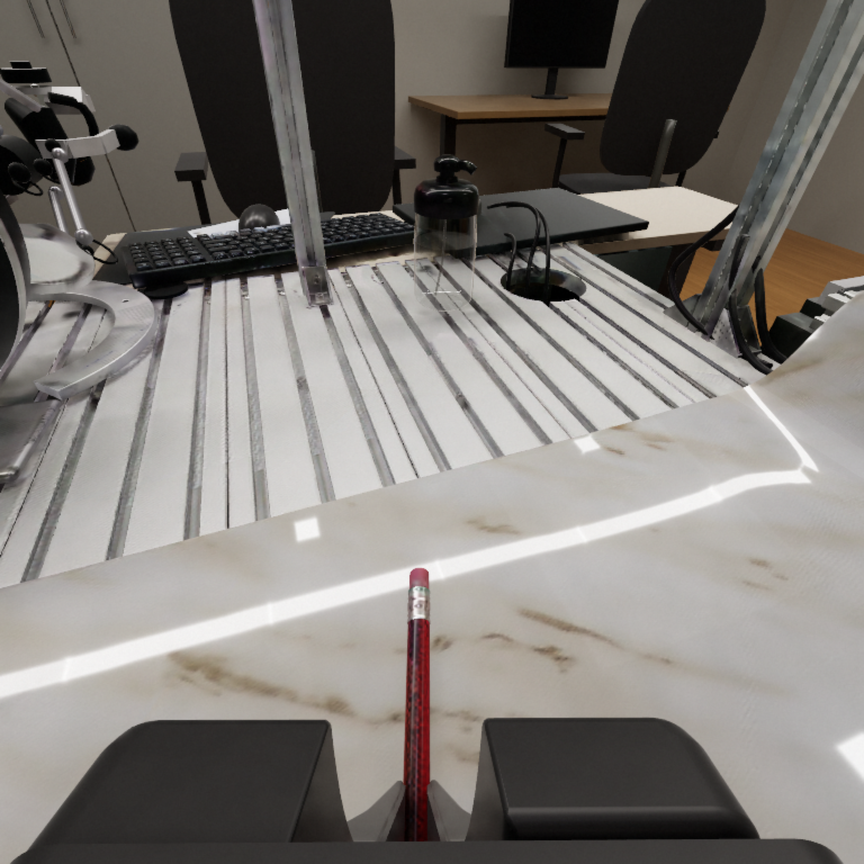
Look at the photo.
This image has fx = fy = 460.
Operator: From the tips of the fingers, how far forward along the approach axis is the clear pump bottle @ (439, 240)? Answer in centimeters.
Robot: 36.8 cm
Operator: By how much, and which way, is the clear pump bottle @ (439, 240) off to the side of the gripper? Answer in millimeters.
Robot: 17 mm to the right
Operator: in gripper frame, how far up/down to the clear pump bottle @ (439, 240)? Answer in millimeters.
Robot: 210 mm up
